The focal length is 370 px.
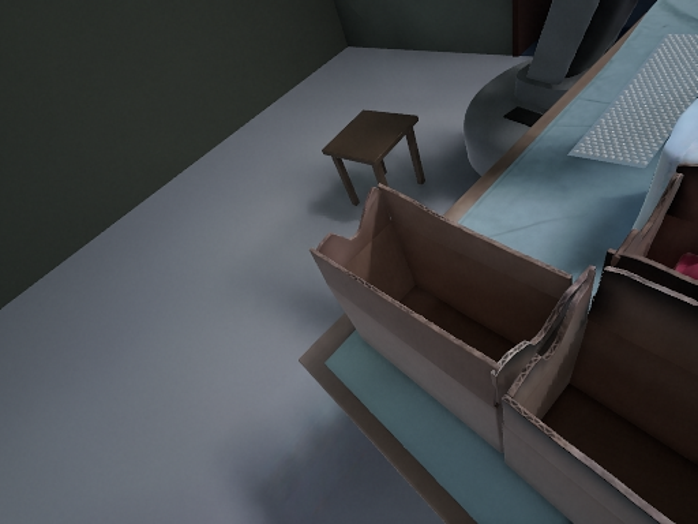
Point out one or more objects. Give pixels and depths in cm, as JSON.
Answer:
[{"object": "brown cardboard box", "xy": [475, 311], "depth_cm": 44.3}]

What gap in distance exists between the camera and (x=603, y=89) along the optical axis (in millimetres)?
660

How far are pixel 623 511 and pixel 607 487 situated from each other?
0.076 ft

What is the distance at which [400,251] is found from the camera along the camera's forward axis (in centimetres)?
46.6

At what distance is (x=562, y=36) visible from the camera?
928mm

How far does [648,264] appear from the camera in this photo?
238 millimetres

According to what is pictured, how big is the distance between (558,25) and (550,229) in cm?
72.7

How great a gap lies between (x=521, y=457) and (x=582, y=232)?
0.33m

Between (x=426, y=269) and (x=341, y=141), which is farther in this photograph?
(x=341, y=141)

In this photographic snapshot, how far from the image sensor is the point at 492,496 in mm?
351

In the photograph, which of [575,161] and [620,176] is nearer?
[620,176]

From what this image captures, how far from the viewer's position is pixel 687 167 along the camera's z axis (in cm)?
27.9

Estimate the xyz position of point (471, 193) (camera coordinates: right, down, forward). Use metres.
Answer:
(0.204, -0.115, 0.611)

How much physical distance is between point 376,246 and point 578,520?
306mm

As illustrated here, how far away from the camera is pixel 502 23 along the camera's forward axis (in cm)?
179.4

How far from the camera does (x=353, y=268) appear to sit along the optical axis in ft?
1.37

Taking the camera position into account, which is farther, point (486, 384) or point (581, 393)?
point (581, 393)

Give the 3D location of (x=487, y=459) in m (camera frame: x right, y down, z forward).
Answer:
(0.141, 0.200, 0.371)
